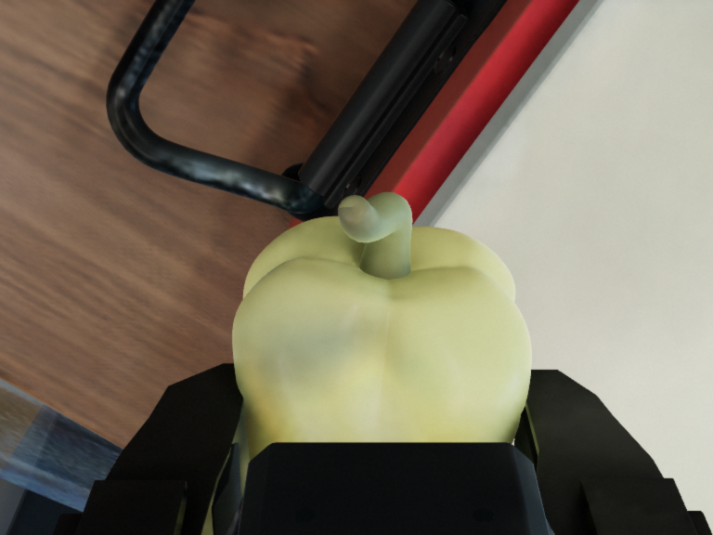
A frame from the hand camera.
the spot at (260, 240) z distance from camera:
34.9 cm
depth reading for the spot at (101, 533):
13.7 cm
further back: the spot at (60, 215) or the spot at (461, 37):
the spot at (60, 215)
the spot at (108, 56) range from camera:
32.5 cm
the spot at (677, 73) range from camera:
22.3 cm
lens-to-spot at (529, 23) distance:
23.5 cm
